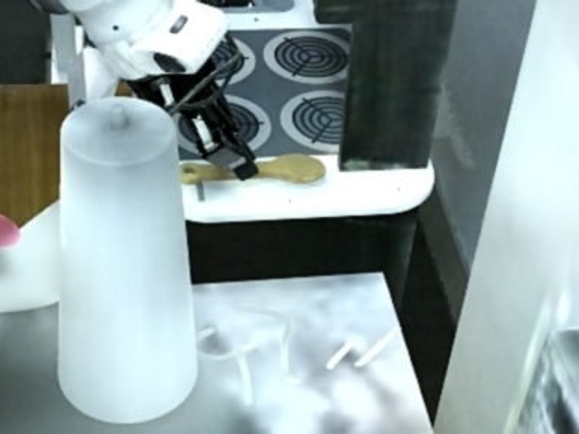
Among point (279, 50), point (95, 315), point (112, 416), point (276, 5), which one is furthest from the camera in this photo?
point (276, 5)

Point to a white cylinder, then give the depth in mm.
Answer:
(116, 369), 658 mm

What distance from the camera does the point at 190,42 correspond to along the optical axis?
0.989m

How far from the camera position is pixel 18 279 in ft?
2.366

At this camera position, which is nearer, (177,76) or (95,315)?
(95,315)

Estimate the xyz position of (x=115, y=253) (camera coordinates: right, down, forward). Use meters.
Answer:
(-0.093, 0.020, 0.606)

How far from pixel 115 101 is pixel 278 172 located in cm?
57.1

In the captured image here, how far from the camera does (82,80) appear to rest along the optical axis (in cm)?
108.3

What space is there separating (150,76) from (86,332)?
0.440 m

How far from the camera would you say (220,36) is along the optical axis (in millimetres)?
1004

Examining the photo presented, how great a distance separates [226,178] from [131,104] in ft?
1.845

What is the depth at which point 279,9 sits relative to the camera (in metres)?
1.457

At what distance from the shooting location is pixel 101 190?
0.581m

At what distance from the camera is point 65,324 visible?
65.9cm

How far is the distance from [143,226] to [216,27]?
1.428 feet

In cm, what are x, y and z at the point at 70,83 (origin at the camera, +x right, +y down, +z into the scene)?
(-21.4, -13.0, 110.4)

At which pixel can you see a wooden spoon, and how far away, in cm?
(279, 166), 118.3 cm

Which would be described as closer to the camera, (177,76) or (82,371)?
(82,371)

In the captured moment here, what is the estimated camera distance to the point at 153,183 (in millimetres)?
587
